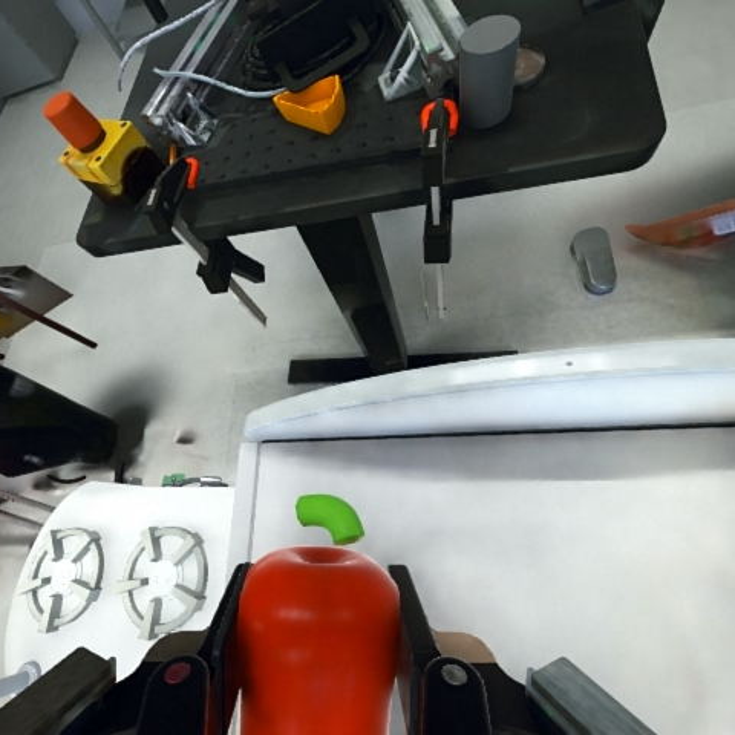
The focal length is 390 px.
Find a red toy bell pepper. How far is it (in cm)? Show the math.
Location: (333, 659)
Opposite edges: (237, 640), (400, 640)
Size in pixels = 400 − 237 = 163 px
True size ≈ 4.0 cm
Depth = focal length × true size / size in pixels = 390 × 4.0 / 163 = 9.6 cm
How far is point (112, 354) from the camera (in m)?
1.35
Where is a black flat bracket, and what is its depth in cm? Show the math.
Location: (331, 20)
Opposite edges: (268, 72), (375, 6)
Size in pixels = √((375 − 268)² + (72 − 6)²) = 126 px
True size ≈ 12.4 cm
Depth = focal length × true size / size in pixels = 390 × 12.4 / 126 = 38.4 cm
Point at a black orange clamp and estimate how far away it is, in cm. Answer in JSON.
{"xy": [435, 121], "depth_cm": 30.4}
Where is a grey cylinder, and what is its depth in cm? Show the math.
Location: (495, 57)
Opposite edges: (459, 71), (514, 71)
Size in pixels = 514 − 459 = 55 px
True size ≈ 4.3 cm
Depth = focal length × true size / size in pixels = 390 × 4.3 / 55 = 30.5 cm
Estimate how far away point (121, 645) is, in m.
0.54
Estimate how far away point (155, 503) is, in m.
0.60
